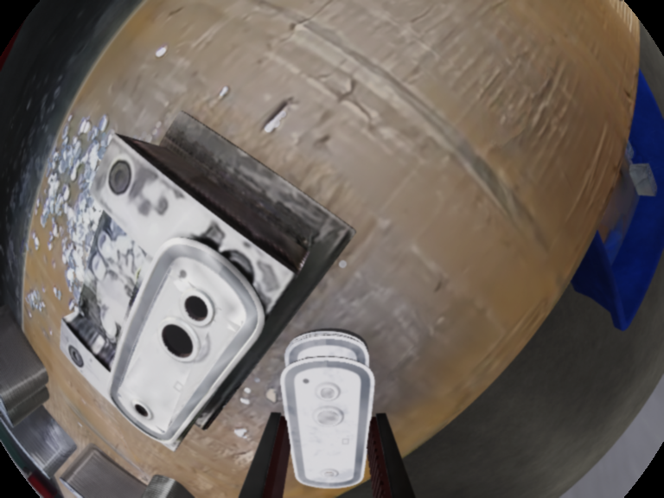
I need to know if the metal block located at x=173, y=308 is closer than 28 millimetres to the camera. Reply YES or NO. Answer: NO
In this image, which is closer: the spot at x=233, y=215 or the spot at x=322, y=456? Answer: the spot at x=233, y=215
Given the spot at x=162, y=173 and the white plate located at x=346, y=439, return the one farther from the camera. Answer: the white plate located at x=346, y=439
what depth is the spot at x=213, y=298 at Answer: 66 millimetres
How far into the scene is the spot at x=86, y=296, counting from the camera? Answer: 82 millimetres
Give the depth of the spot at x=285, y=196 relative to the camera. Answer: 98 millimetres
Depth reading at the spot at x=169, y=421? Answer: 75 millimetres
